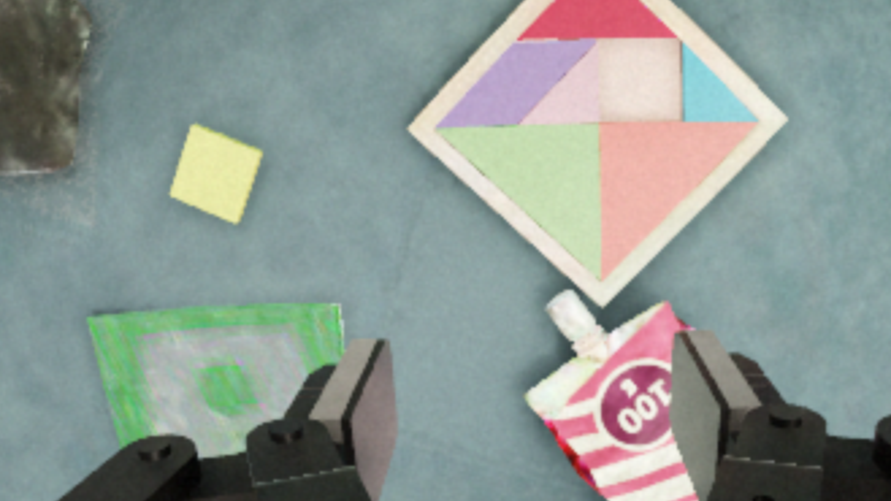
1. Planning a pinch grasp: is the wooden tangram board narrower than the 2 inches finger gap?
no
